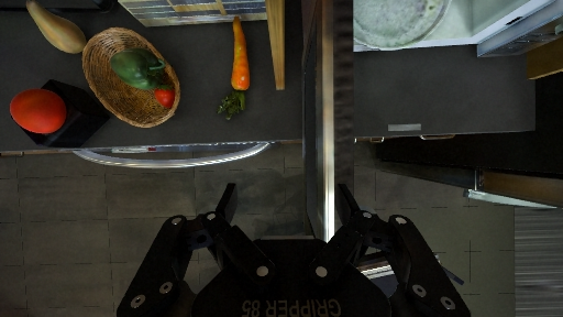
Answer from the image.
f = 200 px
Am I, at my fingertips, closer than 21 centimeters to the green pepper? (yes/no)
No
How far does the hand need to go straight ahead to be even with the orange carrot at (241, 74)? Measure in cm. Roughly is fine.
32 centimeters
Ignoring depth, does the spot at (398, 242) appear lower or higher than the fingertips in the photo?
Lower
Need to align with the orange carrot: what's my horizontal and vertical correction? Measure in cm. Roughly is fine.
9 centimeters to the left, 8 centimeters up
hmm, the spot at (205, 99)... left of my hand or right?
Left
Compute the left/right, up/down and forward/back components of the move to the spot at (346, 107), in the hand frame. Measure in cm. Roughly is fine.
6 centimeters to the right, 6 centimeters up, 5 centimeters forward
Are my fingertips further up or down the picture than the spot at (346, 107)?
Down
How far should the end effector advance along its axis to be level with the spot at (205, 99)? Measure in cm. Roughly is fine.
34 centimeters
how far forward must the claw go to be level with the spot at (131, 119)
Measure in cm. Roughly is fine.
27 centimeters
